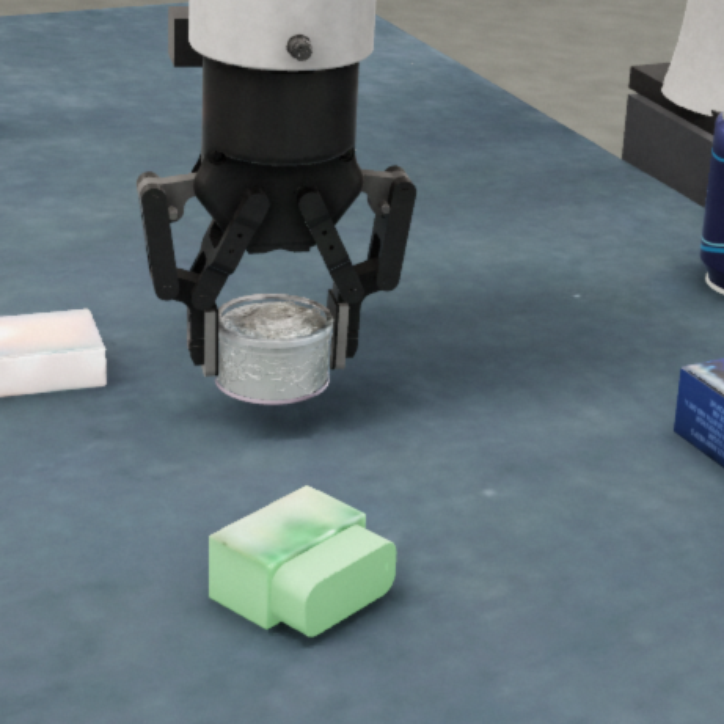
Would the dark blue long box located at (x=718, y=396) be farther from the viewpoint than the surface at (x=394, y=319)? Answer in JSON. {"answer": false}
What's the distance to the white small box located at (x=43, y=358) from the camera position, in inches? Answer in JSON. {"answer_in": 37.8}
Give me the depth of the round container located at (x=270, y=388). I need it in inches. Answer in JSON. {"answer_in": 36.1}
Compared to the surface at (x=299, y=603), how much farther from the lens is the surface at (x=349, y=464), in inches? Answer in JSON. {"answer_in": 5.9}
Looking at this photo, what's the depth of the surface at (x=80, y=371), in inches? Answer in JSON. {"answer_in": 38.2}
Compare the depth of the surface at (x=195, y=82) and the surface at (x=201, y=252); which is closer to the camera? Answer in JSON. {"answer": "surface at (x=201, y=252)"}
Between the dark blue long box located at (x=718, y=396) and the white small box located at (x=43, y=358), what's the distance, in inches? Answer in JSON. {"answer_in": 13.7}
